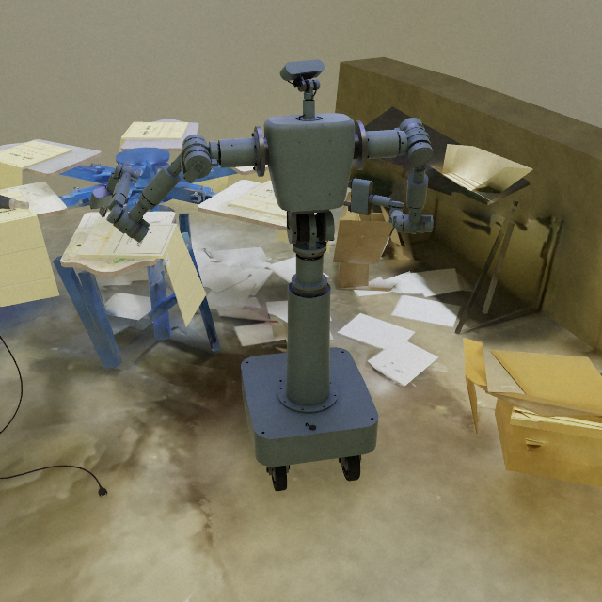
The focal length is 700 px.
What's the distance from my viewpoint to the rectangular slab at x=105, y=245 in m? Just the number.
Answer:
2.74
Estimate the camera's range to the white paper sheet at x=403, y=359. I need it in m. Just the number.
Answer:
3.71
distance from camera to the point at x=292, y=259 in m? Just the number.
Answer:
4.71
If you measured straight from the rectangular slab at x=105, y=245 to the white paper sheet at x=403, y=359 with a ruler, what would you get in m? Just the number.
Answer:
1.71
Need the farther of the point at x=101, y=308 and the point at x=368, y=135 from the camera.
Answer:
point at x=101, y=308
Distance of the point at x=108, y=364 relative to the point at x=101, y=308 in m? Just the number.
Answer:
0.31
